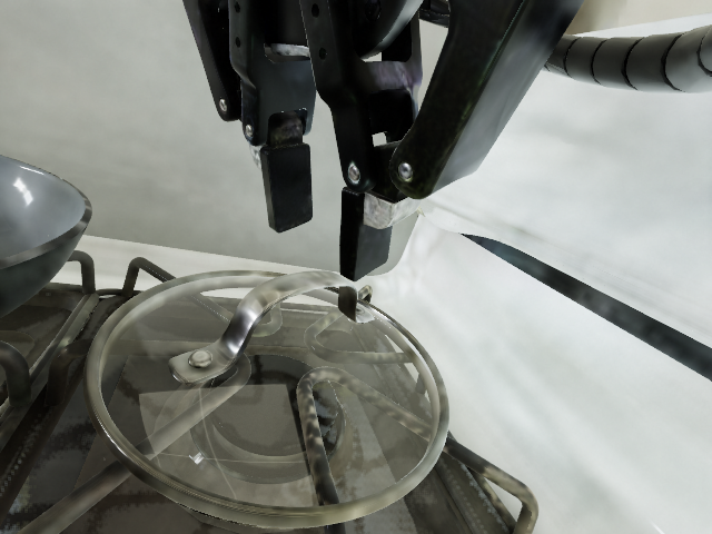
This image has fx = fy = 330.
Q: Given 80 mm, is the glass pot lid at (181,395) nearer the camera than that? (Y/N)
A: N
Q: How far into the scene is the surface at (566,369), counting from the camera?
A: 219 mm
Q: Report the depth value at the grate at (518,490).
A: 152 mm
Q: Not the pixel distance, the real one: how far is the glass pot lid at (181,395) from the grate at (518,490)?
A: 152 mm
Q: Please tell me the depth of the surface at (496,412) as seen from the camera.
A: 242 mm
